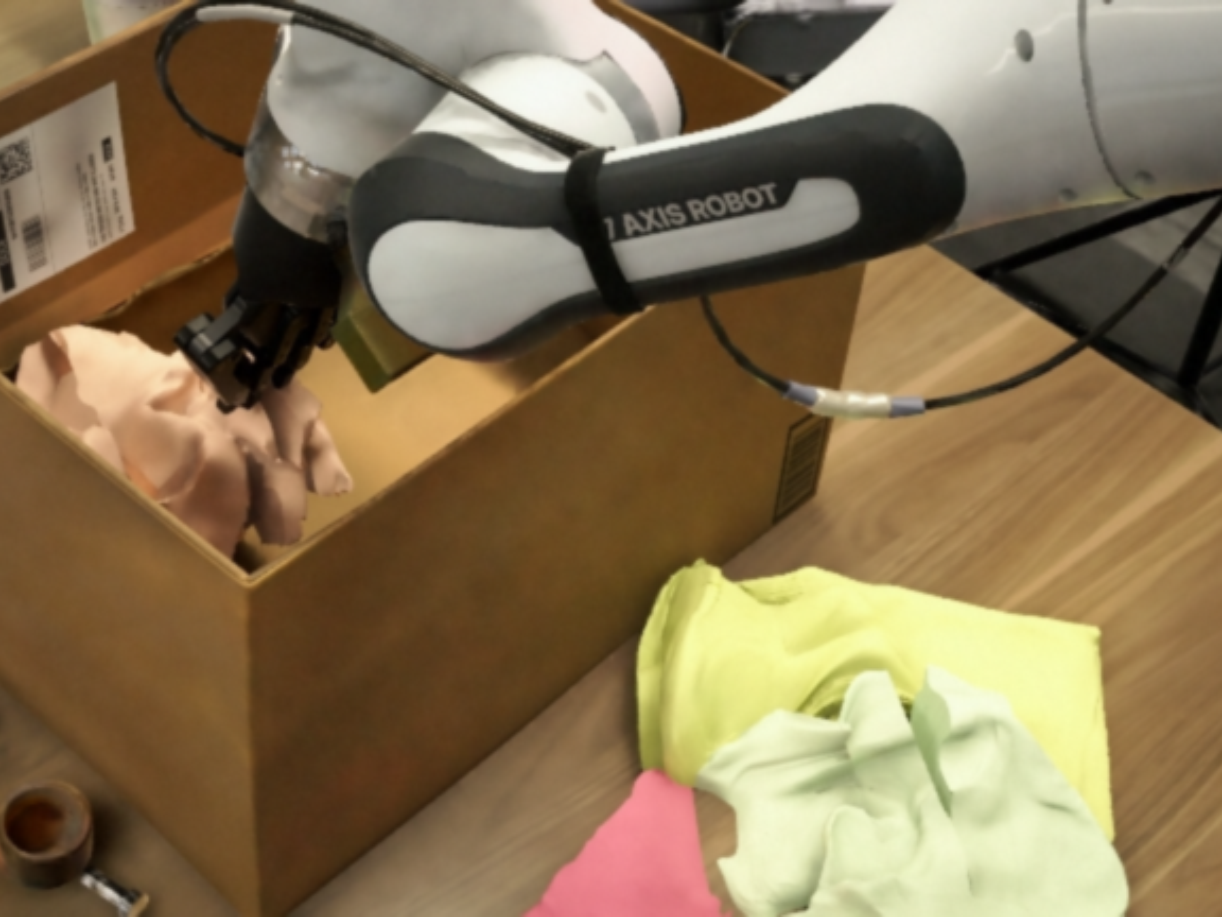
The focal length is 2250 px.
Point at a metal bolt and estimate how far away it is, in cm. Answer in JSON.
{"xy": [136, 898], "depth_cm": 113.8}
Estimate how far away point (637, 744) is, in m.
1.245
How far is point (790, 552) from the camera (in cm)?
135.6
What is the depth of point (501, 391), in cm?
142.8
